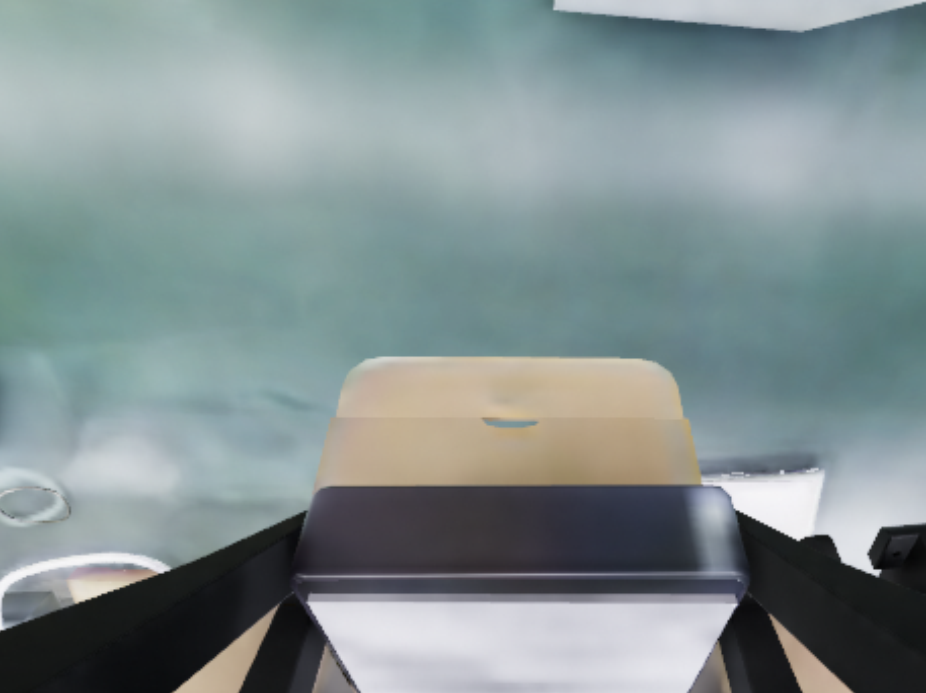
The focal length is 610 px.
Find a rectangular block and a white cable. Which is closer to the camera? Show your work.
Rectangular block: at (503, 677), depth ≈ 11.8 cm
White cable: at (9, 580), depth ≈ 29.9 cm
Comparison: 11.8 < 29.9
Closer to the camera: rectangular block
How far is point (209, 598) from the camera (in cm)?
7.3
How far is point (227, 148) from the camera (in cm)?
27.6
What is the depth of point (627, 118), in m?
0.272
